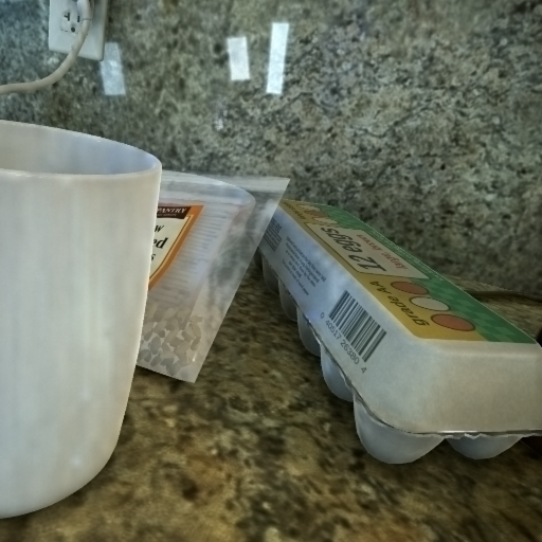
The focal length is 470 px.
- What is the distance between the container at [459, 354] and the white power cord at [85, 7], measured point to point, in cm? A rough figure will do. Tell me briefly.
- ~53 centimeters
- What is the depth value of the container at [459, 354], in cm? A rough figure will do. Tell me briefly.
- 20 centimeters or so.
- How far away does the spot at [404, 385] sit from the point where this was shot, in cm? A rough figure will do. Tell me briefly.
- It's about 20 centimeters away.
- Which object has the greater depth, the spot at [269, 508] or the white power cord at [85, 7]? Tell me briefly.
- It would be the white power cord at [85, 7].
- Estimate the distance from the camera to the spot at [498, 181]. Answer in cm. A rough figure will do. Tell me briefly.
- Estimated at 51 centimeters.
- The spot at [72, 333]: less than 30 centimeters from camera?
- yes
